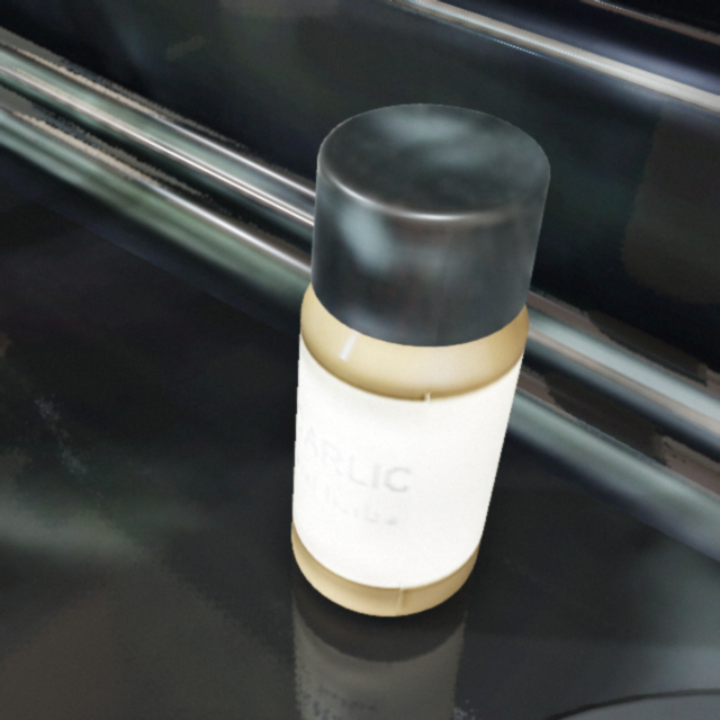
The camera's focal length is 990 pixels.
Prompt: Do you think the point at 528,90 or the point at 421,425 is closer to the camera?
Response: The point at 421,425.

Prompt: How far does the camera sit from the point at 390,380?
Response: 17.7 cm.

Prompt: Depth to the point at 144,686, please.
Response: 20.8 cm.

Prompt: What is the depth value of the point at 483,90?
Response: 26.2 cm.

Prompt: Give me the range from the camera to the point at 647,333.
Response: 26.3 cm.

